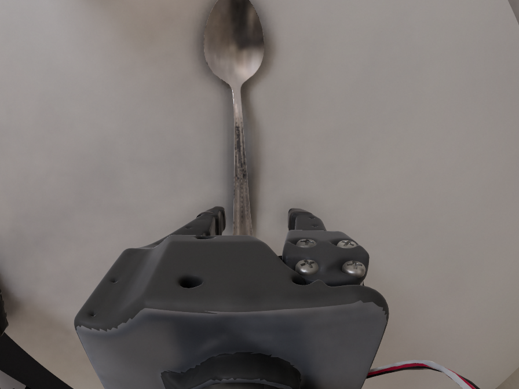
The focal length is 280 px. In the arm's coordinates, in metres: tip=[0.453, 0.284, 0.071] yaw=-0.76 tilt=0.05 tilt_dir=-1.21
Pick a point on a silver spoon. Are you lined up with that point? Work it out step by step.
Silver spoon: pixel (223, 53)
Spot straight below the gripper: (248, 202)
Gap right in the picture ≈ -0.015 m
Gap up in the picture ≈ 0.084 m
Picture right, in the arm's axes = (cos(yaw), sin(yaw)) = (cos(-0.76), sin(-0.76)) = (0.725, -0.689)
Picture up, in the arm's axes = (-sin(yaw), cos(yaw)) = (0.689, 0.725)
Move = gap right * picture right + gap up * picture up = -0.015 * (0.725, -0.689) + 0.084 * (0.689, 0.725) = (0.047, 0.071) m
Goal = tip + move = (0.453, 0.284) + (0.047, 0.071) = (0.500, 0.355) m
Length of the move = sqrt(0.047^2 + 0.071^2) = 0.085 m
Lined up (within 0.02 m)? 0.085 >= 0.02, so no
